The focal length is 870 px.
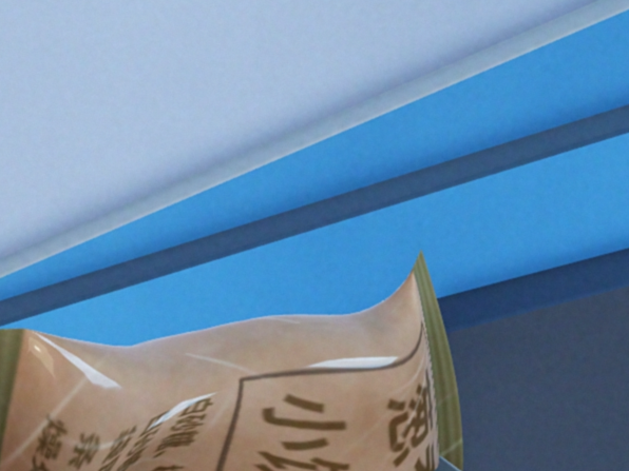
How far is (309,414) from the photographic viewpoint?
9.4cm

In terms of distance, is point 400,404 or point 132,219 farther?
point 132,219

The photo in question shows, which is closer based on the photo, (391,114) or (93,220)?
(391,114)

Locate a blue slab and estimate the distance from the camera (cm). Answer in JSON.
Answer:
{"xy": [489, 95], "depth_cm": 19.4}

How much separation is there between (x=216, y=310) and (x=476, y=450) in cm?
6.5

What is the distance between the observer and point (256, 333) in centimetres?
9.7

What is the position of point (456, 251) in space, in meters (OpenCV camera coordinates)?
(0.031, 0.003, 0.190)

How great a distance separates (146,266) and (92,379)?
0.370ft

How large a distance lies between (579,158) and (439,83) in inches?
1.36

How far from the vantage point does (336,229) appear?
0.188 meters

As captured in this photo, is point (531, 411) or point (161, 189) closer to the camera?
point (531, 411)

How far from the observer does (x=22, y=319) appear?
0.637 ft

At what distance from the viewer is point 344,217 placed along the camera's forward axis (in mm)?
187

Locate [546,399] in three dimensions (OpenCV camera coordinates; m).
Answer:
(0.049, 0.035, 0.186)

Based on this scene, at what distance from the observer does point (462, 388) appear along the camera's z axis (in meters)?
0.185

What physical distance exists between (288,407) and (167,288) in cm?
10.4

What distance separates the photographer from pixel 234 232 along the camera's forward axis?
0.199 metres

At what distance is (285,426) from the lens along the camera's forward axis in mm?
93
